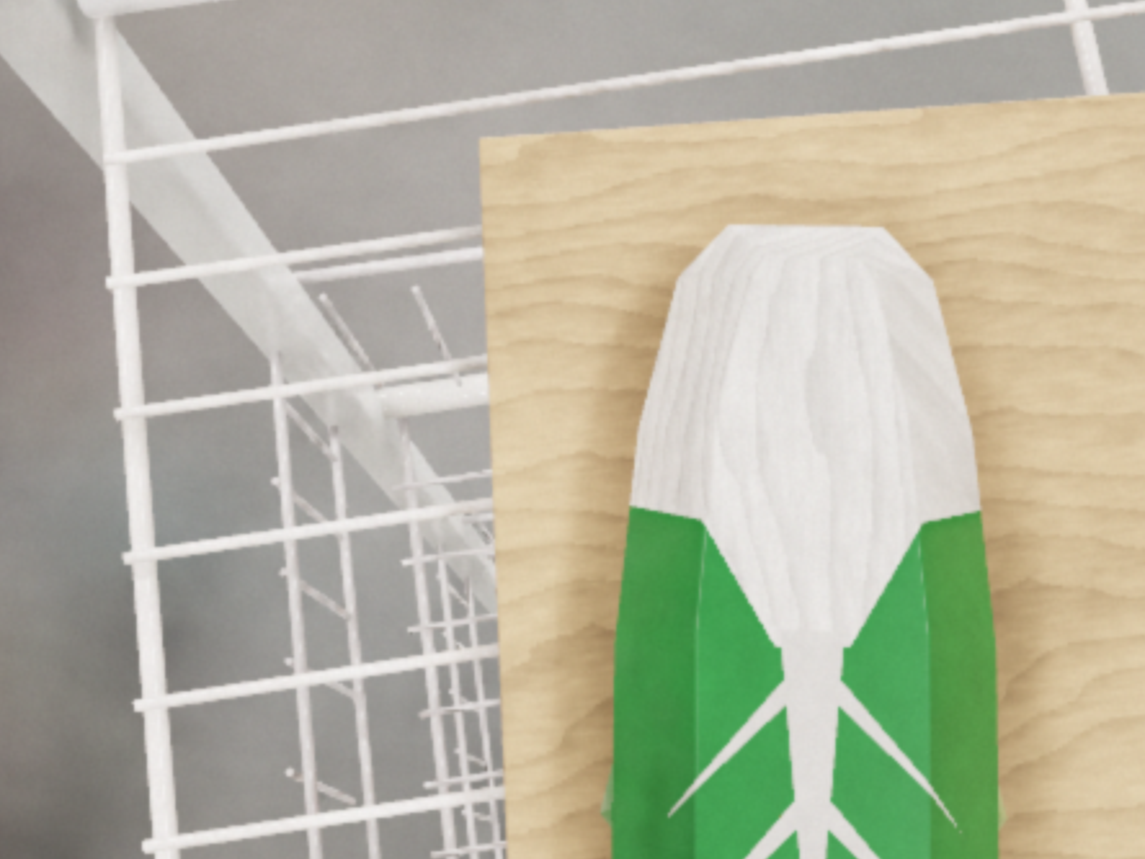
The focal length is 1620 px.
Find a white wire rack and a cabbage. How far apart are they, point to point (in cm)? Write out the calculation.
White wire rack: pixel (112, 94), depth ~ 27.4 cm
Cabbage: pixel (826, 398), depth ~ 20.7 cm
Difference across the image ~ 12.7 cm
Depth difference = 27.4 - 20.7 = 6.7 cm
Total distance = sqrt(difference across the image**2 + depth difference**2) = sqrt(12.7**2 + 6.7**2) = 14.4 cm
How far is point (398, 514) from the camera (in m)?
0.252
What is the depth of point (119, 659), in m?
1.103
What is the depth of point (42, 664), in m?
1.102
